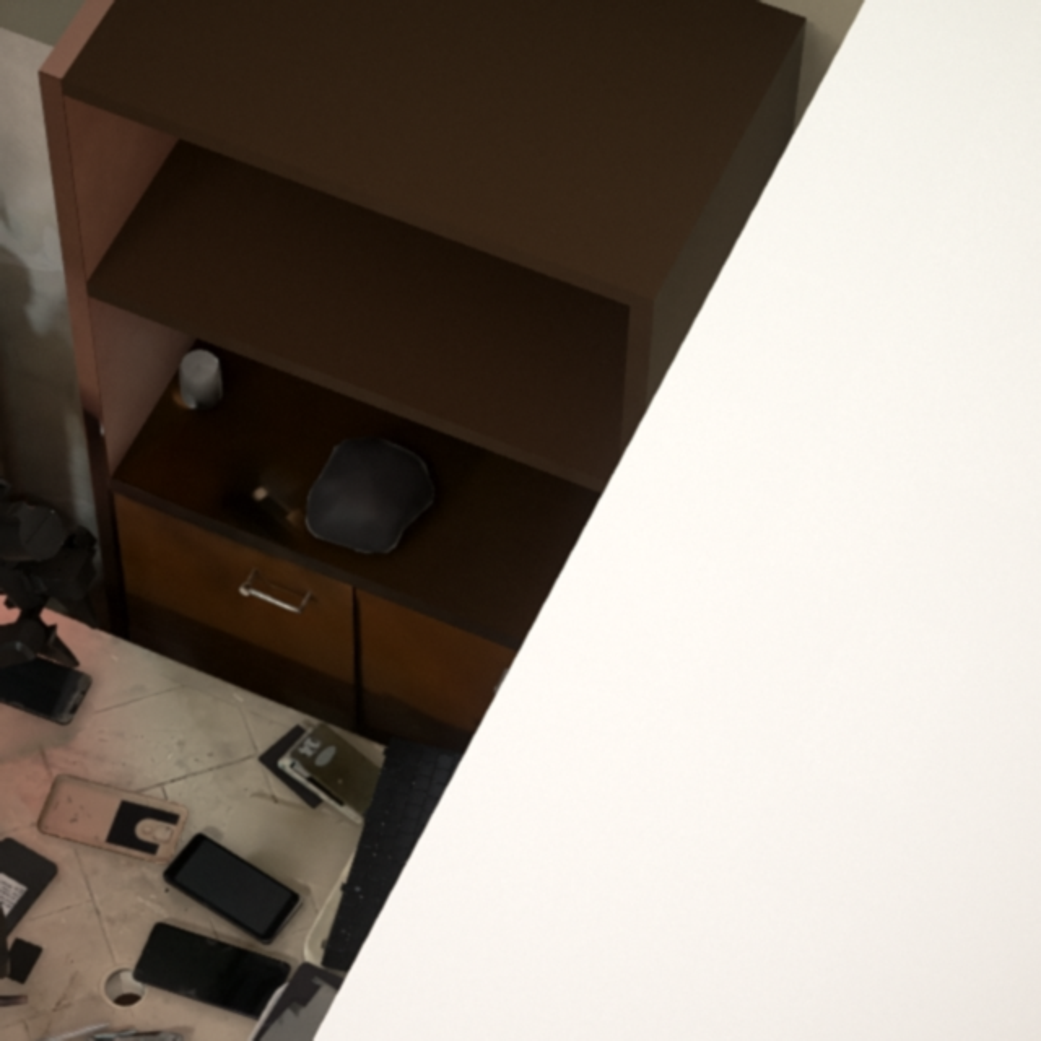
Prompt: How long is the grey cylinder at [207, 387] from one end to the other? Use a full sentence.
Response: A ruler laid along the grey cylinder at [207, 387] would read about 0.07 metres.

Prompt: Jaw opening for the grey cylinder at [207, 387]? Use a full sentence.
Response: To grasp the grey cylinder at [207, 387], the gripper must open about 0.05 metres.

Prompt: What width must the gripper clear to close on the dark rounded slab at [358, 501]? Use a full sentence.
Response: From the image, the width of the dark rounded slab at [358, 501] is estimated at 0.12 metres.

